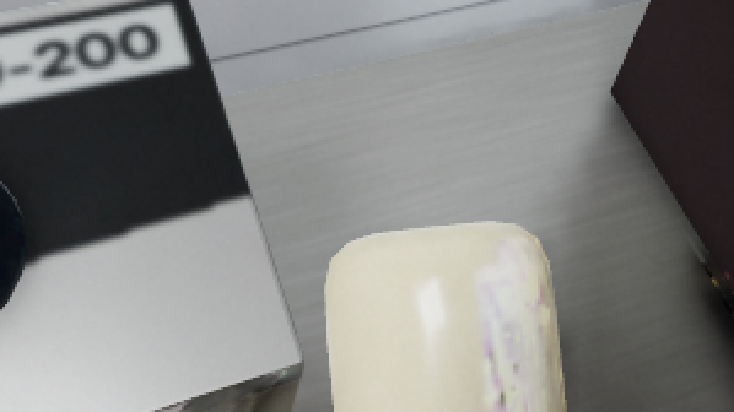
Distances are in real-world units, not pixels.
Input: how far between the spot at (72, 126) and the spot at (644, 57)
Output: 39.5 centimetres
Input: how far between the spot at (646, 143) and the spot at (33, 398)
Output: 44.2 centimetres
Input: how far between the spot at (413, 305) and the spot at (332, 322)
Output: 1.8 centimetres
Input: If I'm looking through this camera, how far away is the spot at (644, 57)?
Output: 57.8 centimetres or so.
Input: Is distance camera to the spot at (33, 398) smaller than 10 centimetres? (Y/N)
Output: N
